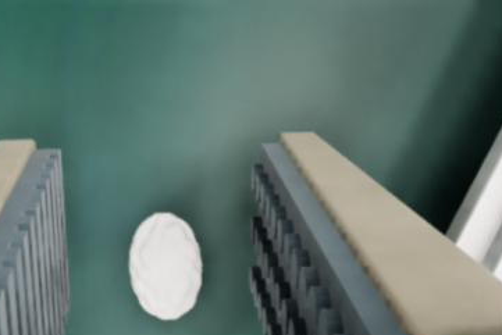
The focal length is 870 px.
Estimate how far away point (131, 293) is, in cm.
11.5
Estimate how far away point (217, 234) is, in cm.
11.3
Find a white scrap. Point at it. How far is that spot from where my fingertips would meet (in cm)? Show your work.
Where the fingertips would meet: pixel (157, 229), depth ≈ 9.9 cm
White scrap: pixel (163, 281), depth ≈ 11.1 cm
Ahead = object depth - fingertip depth = 11.1 - 9.9 = 1.2 cm
Right of the fingertips ≈ 0.1 cm
Down from the fingertips ≈ 0.6 cm
Distance = √(ahead² + right² + down²) = √(1.2² + 0.1² + 0.6²) = 1.3 cm
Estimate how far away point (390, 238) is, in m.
0.06
